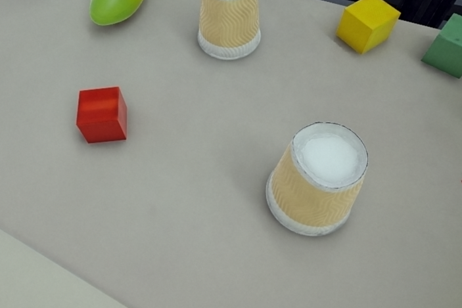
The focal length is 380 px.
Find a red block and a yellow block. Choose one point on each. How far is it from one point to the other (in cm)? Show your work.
Red block: at (104, 122), depth ≈ 35.0 cm
Yellow block: at (357, 27), depth ≈ 39.4 cm
Offset in the image plane ≈ 27.1 cm
Depth offset = 39.4 - 35.0 = 4.4 cm
Total distance = sqrt(offset in the image plane^2 + depth offset^2) = sqrt(27.1^2 + 4.4^2) = 27.5 cm
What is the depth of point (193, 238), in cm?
32.2
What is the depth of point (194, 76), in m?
0.415
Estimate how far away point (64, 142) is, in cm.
38.6
